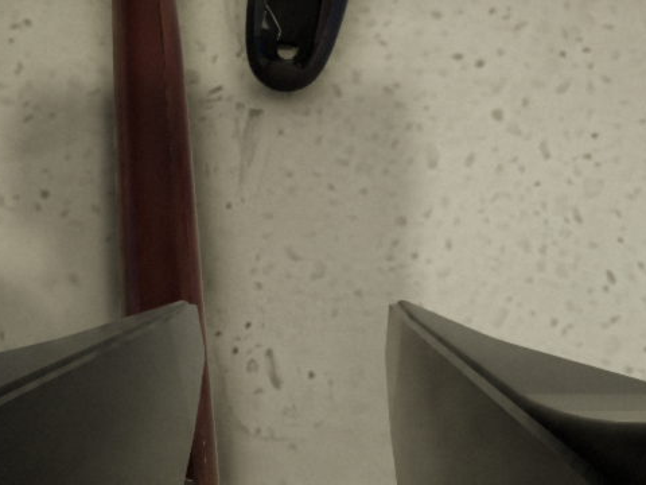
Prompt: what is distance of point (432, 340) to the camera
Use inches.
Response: 2.9 inches.

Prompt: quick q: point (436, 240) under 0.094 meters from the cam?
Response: No.

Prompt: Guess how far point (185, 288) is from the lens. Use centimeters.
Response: 19.1 centimeters.

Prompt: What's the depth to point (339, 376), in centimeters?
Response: 19.1 centimeters.

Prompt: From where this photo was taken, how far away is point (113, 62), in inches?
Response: 8.1 inches.

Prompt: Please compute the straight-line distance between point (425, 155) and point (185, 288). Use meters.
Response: 0.069 meters.

